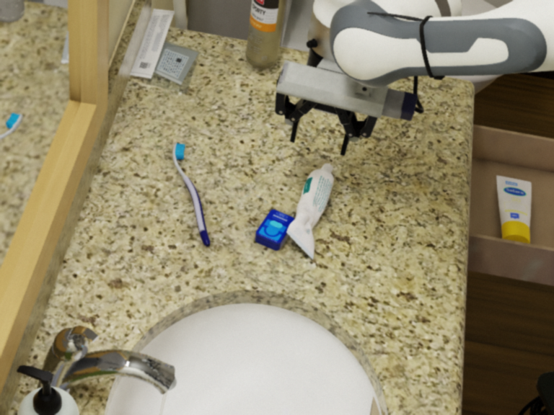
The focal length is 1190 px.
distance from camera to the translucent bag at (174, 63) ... 187cm.
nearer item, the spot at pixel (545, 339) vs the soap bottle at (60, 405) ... The soap bottle at (60, 405).
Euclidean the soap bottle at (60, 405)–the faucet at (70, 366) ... 12cm.
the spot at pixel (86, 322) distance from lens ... 151cm.
